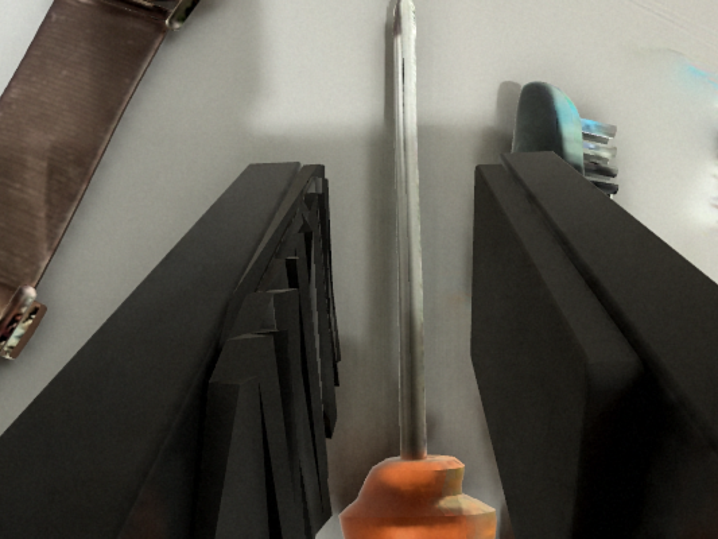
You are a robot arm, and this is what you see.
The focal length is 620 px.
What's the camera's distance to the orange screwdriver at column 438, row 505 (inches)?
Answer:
3.2 inches
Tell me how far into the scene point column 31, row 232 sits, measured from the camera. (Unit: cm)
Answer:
10.2 centimetres
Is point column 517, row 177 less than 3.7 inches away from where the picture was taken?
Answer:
yep
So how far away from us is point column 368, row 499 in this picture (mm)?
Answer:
85 millimetres
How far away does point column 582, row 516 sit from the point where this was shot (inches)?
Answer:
1.5 inches
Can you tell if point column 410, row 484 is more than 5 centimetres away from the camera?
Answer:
yep
